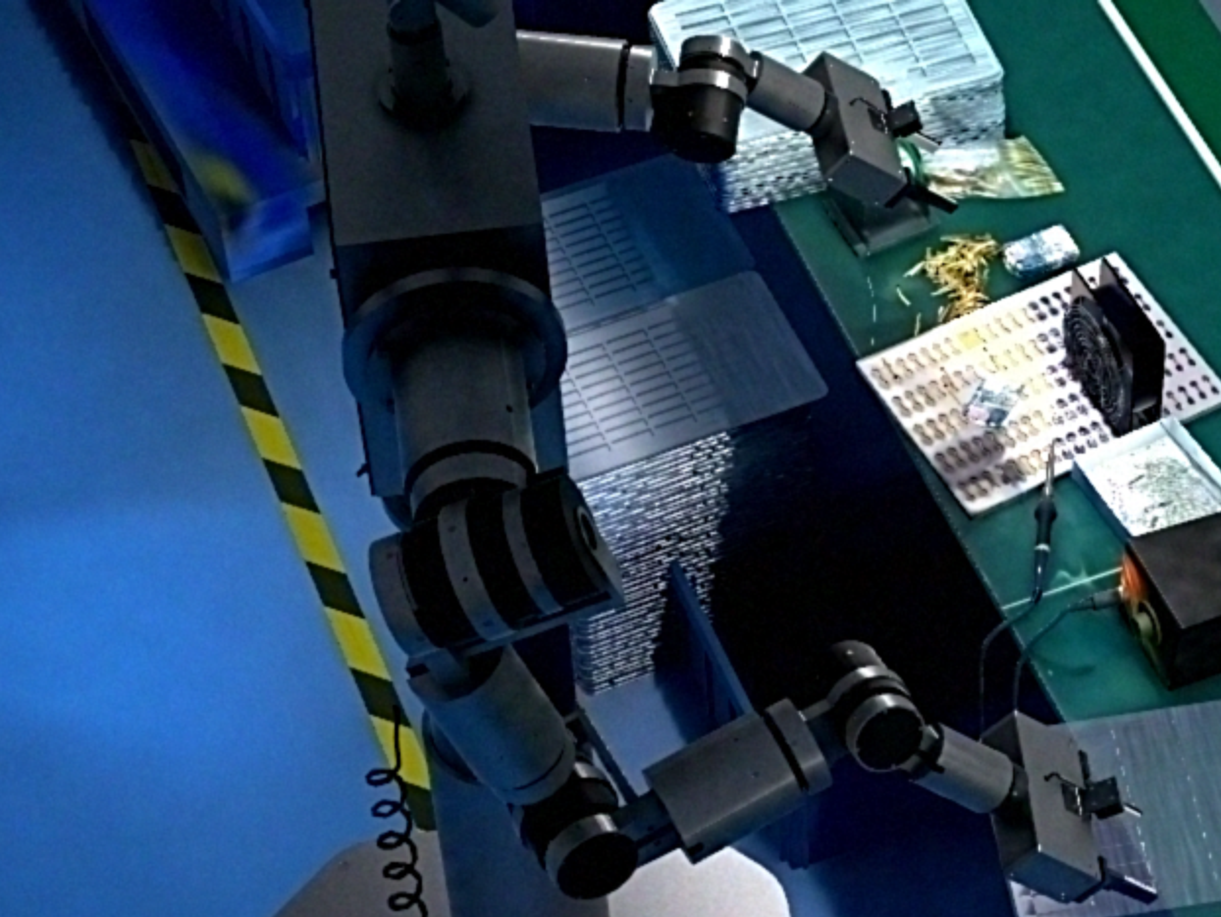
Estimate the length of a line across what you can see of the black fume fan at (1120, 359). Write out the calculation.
True size ≈ 16.8 cm
Opposite edges: (1070, 285), (1159, 418)
Apparent size = √((1159 - 1070)² + (418 - 285)²) = 160 px
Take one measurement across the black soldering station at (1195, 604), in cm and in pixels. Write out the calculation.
True size ≈ 15.6 cm
Opposite edges: (1168, 526), (1220, 673)
Apparent size = √((1220 - 1168)² + (673 - 526)²) = 156 px
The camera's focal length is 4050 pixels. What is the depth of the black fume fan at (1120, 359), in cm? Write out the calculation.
Distance from the camera = focal length × true size / apparent size = 4050 × 16.8 / 160 = 425.2 cm
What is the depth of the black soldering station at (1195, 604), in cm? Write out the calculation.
Distance from the camera = focal length × true size / apparent size = 4050 × 15.6 / 156 = 405.0 cm
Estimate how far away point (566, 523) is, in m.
2.979
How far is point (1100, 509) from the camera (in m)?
4.198
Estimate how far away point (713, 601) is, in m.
5.010
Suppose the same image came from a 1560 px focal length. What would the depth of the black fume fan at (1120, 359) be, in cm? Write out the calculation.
Distance from the camera = focal length × true size / apparent size = 1560 × 16.8 / 160 = 163.8 cm
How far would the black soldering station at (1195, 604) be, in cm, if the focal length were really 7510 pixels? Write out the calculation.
Distance from the camera = focal length × true size / apparent size = 7510 × 15.6 / 156 = 751.0 cm
